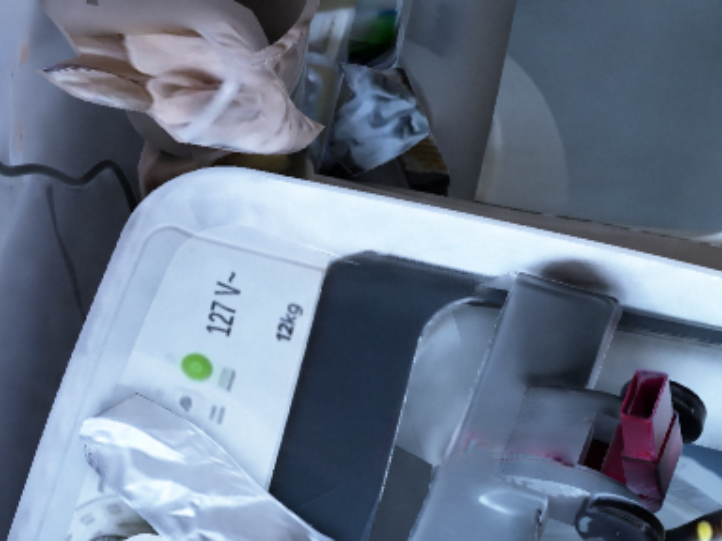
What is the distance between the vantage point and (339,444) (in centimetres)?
203.8

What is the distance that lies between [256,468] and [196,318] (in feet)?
0.347

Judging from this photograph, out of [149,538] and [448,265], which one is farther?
[448,265]

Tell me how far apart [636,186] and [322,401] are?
281 millimetres

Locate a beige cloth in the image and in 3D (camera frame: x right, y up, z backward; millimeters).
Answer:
[117, 44], at (-152, 142, -2088)

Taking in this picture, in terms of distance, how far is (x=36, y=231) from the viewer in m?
2.206

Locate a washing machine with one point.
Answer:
(160, 314)

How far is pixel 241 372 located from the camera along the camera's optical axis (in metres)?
2.048

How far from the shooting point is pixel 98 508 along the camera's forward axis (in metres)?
1.969

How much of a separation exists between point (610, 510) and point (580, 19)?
0.437 m

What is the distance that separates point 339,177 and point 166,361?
0.847 feet

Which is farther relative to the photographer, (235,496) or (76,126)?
(76,126)

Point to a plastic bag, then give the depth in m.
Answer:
(222, 498), 1.985 m

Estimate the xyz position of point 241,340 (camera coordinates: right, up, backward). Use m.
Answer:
(-0.074, -0.043, -2.060)

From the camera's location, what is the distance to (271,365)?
205.8 centimetres

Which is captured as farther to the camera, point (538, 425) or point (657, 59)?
point (657, 59)

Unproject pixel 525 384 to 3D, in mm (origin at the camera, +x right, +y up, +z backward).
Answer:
(100, -69, -2033)

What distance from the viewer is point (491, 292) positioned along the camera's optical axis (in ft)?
6.907

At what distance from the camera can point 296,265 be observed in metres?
2.101

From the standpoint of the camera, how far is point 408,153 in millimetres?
2207
